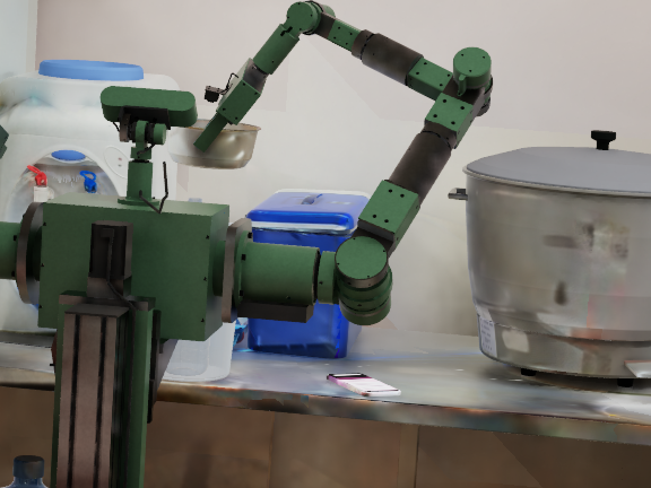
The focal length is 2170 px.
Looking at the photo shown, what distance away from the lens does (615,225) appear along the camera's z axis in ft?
12.87

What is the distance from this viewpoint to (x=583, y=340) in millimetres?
3998

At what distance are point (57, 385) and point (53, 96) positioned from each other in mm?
995

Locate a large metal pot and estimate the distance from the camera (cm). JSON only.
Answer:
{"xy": [530, 272], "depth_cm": 398.6}

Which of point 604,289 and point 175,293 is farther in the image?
point 604,289

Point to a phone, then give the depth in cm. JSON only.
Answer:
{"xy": [370, 388], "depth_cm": 388.5}

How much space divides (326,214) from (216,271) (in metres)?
0.75

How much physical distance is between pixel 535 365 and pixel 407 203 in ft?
2.43

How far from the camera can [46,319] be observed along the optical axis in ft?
11.29

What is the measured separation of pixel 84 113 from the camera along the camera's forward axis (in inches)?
163.93

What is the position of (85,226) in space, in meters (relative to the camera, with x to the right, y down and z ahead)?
(-0.378, -0.028, 3.412)

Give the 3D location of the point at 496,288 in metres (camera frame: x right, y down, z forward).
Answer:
(0.321, 0.084, 4.054)

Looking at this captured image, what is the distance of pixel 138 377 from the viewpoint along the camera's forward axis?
3300 mm

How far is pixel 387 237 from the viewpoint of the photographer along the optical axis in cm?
340.4

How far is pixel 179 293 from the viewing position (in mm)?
3405

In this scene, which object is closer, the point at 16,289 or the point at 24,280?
the point at 24,280

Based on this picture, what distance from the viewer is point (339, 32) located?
12.110 ft

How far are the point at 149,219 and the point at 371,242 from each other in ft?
1.15

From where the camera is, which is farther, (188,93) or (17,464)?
(17,464)
